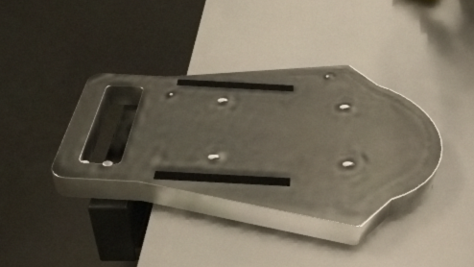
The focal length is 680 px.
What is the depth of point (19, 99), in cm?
157.1
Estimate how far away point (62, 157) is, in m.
0.483
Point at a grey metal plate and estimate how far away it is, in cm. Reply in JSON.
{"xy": [378, 161], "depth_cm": 49.5}
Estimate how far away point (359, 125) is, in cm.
52.5
